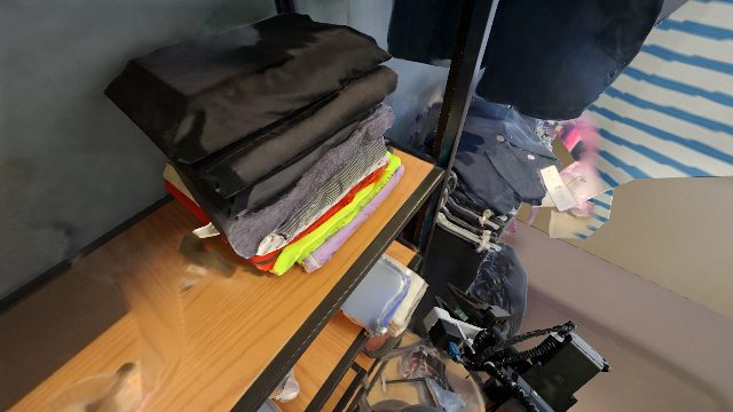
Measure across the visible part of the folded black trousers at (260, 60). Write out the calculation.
True size ≈ 25.8 cm
Opposite edges: (135, 124), (334, 24)
Size in the image = √((334 − 135)² + (124 − 24)²) = 223 px
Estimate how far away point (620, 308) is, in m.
1.474
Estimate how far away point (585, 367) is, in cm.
30.5
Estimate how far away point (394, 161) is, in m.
0.428
